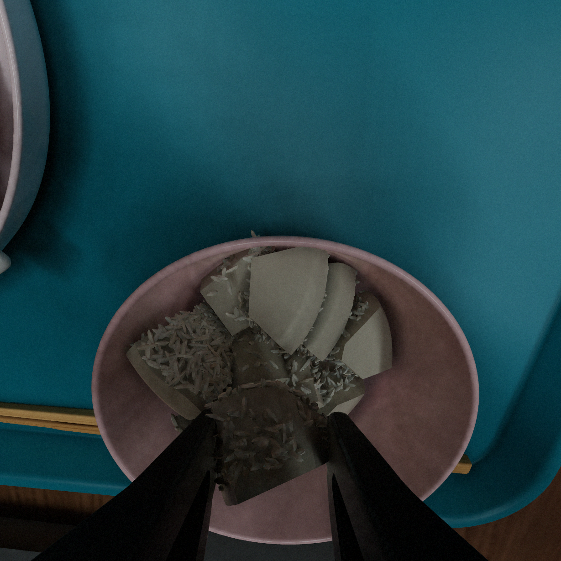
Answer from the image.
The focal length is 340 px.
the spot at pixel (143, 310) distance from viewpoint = 10.3 cm
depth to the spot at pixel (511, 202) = 12.6 cm
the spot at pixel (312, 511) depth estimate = 13.3 cm
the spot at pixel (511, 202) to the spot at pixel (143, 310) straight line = 13.6 cm
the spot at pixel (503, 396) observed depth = 16.0 cm
